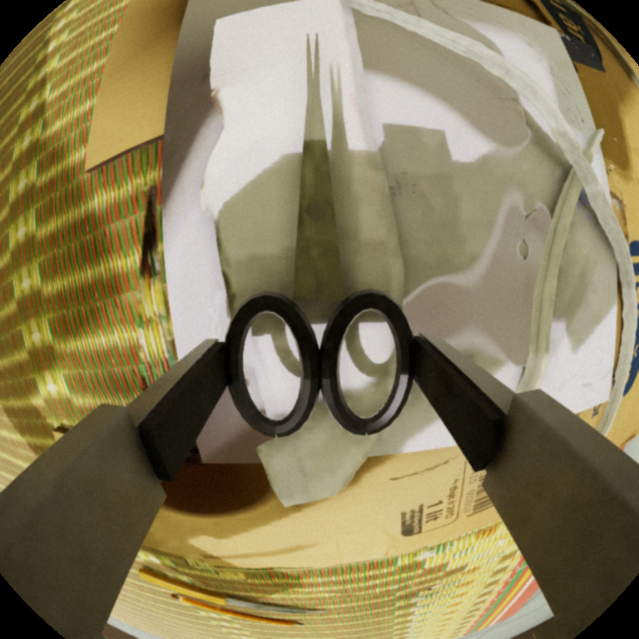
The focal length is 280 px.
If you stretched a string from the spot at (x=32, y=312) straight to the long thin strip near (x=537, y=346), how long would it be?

11.7 inches

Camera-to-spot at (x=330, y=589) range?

6.7 inches

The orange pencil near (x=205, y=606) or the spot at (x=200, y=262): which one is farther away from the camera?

the orange pencil near (x=205, y=606)

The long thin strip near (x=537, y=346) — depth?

4.0 inches

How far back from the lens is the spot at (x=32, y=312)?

4.8 inches

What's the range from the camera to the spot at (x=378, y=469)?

5.0 inches

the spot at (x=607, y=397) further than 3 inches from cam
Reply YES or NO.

YES

